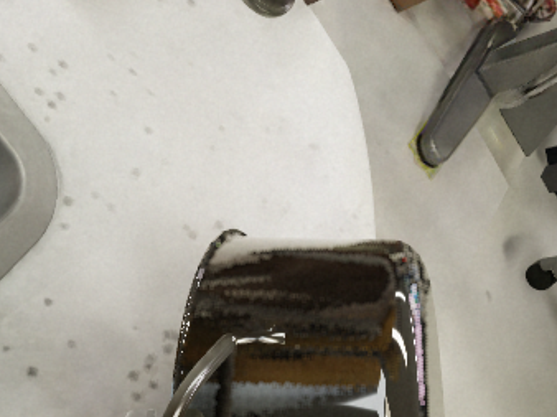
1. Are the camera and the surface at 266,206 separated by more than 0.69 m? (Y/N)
N.
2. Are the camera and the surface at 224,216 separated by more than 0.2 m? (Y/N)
Y.
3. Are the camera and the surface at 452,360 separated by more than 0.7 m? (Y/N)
Y.
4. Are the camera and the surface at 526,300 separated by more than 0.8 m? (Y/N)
Y.
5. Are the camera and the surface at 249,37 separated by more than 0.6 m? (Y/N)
N.
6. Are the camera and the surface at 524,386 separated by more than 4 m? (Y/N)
N.
